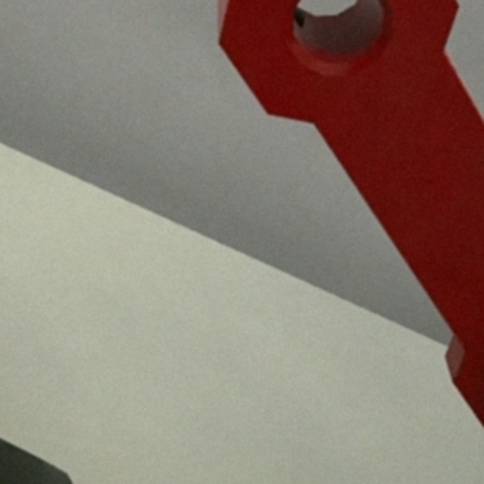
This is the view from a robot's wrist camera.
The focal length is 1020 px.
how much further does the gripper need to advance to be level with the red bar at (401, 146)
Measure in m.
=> approx. 0.049 m
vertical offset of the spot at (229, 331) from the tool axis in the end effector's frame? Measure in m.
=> 0.158 m down
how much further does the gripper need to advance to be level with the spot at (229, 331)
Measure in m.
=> approx. 0.352 m
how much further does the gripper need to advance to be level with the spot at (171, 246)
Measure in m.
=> approx. 0.395 m
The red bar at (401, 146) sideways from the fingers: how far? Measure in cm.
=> 1.4 cm right
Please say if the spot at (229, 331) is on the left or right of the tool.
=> left
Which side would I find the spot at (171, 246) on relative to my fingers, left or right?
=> left
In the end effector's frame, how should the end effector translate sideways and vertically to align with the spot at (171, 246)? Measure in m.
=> 0.075 m left / 0.133 m down
